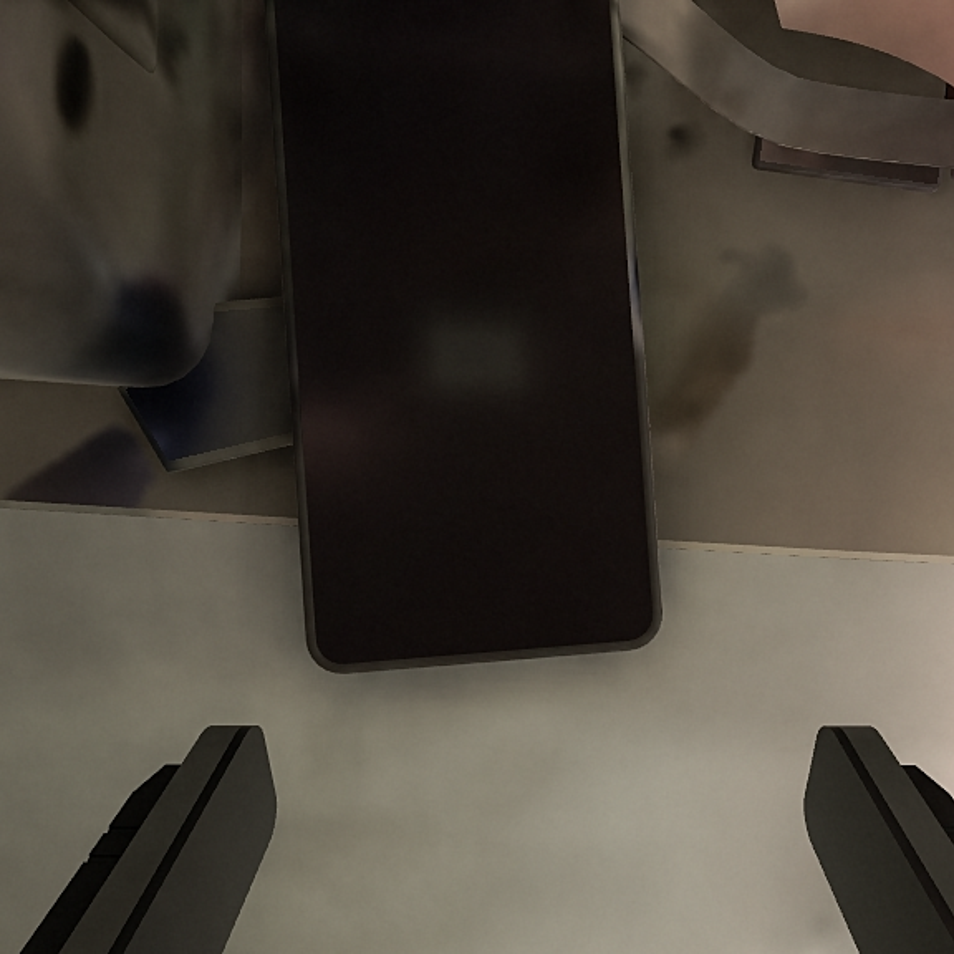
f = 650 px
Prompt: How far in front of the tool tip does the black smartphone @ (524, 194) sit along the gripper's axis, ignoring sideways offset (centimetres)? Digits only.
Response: 6.7

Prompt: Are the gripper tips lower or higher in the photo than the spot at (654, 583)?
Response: Lower.

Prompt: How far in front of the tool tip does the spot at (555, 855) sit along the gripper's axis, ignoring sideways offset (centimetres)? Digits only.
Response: 3.3

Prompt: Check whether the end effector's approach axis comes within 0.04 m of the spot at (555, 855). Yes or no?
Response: No.

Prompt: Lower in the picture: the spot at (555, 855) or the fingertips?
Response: The spot at (555, 855).

